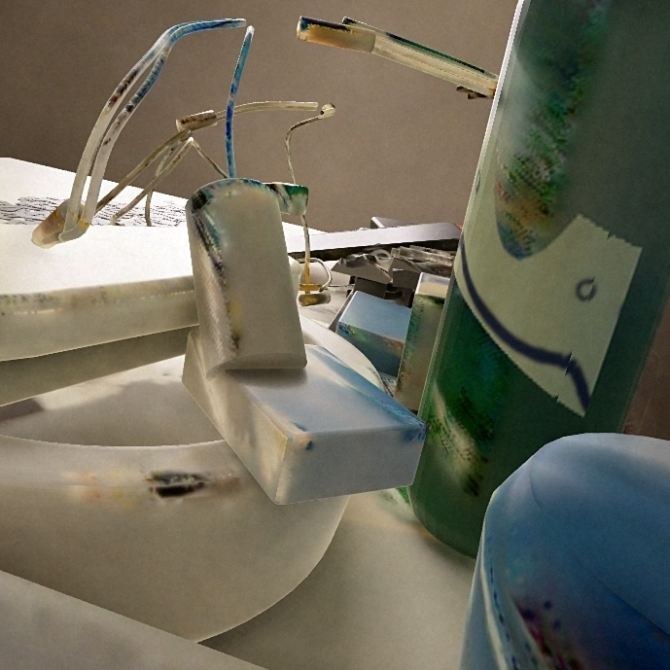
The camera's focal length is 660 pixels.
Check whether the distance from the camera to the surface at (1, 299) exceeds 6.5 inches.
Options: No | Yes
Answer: No
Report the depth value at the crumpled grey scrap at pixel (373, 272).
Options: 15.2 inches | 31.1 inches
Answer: 15.2 inches
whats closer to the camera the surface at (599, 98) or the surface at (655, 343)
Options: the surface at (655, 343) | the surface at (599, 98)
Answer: the surface at (599, 98)
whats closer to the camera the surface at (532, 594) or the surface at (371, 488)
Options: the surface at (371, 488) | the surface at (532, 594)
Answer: the surface at (532, 594)
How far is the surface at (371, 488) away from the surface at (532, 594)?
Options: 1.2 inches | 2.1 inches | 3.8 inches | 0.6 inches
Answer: 2.1 inches
